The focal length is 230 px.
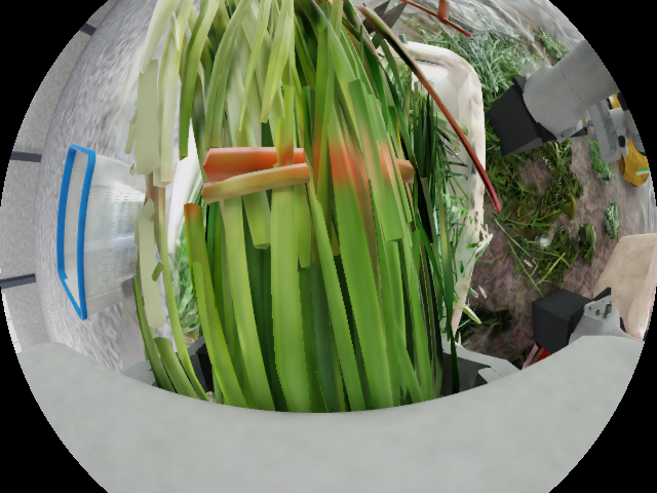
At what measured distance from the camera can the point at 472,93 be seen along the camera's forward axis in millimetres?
216

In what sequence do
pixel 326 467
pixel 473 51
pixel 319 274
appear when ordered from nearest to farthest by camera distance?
pixel 326 467 < pixel 319 274 < pixel 473 51

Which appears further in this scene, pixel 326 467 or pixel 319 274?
pixel 319 274

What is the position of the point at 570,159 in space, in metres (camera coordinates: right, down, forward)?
(0.786, -0.282, 0.397)

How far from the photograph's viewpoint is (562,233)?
441mm

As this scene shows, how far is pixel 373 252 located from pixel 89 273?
3.359ft

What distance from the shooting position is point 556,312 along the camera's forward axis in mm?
385

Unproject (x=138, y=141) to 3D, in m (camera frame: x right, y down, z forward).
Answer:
(-0.046, -0.025, 0.037)

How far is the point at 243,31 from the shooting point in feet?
0.138

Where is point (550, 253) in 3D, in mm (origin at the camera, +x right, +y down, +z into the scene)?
(670, 20, 454)

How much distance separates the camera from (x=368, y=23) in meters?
0.077

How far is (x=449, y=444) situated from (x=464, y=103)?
363 millimetres

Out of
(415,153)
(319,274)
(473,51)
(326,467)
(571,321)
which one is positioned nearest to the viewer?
(326,467)

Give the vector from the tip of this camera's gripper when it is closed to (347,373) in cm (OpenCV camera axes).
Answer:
(0.7, -2.1, -4.8)

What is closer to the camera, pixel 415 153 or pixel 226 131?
pixel 226 131

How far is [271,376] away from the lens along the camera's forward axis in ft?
0.151

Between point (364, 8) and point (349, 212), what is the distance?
0.078 m

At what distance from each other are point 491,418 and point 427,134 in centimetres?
23.0

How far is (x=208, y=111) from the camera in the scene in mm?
34

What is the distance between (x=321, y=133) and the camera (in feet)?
0.136

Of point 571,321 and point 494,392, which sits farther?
point 571,321

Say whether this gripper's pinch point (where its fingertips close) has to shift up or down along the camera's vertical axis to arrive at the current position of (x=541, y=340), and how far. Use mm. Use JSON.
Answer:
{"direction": "down", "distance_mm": 251}

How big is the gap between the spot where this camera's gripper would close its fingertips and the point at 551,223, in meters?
0.818

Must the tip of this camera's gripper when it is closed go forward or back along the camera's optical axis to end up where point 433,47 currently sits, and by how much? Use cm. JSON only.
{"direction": "forward", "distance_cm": 12.9}

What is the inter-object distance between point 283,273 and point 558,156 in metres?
0.851

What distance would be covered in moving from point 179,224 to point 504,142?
79.1cm

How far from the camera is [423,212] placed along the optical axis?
66 millimetres
